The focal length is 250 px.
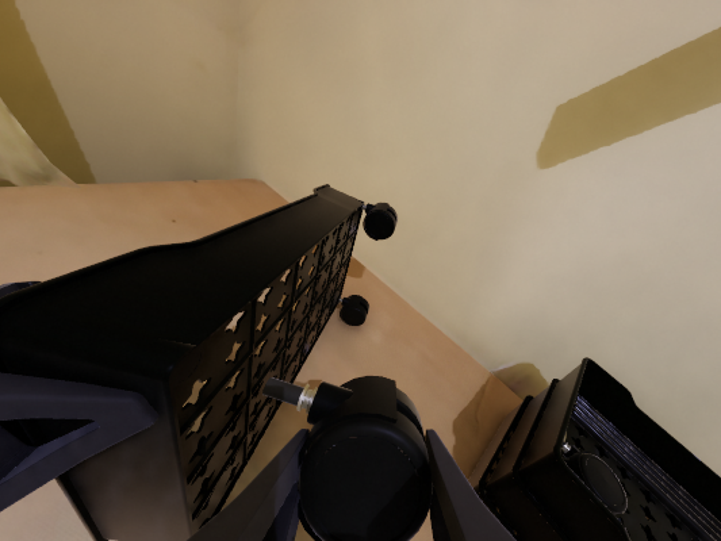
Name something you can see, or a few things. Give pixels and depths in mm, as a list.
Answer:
- black plastic crate [190,303]: 119 mm
- black caster wheel [372,468]: 79 mm

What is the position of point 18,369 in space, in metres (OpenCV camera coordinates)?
(-0.117, 0.035, 0.102)

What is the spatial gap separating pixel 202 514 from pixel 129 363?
0.15 meters

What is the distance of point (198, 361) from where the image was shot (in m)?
0.11

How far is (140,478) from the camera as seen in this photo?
0.13 metres

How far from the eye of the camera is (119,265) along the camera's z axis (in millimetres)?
126

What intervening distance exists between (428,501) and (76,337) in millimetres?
127

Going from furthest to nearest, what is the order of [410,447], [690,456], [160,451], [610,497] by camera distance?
[690,456]
[610,497]
[160,451]
[410,447]

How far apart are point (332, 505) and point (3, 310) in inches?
4.85

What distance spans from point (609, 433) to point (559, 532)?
0.520 ft

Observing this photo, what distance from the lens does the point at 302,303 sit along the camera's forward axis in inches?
9.40

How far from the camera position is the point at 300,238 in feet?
0.67

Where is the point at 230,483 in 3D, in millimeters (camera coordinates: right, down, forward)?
(-98, 167, 210)

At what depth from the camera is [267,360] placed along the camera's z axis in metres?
0.20

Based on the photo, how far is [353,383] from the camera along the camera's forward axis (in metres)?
0.11

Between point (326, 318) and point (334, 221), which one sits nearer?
point (334, 221)

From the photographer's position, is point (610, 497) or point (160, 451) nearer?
point (160, 451)

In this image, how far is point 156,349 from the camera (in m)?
0.10
